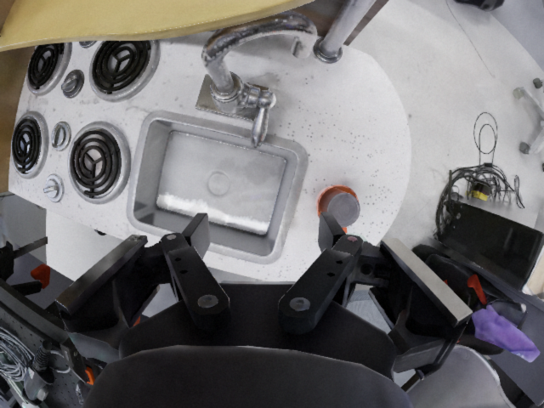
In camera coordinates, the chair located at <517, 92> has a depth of 0.818 m.
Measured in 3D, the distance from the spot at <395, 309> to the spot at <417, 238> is 1.071 m.
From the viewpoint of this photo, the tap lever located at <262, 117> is 0.293 m away.
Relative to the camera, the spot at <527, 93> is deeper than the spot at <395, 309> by 0.677 m.
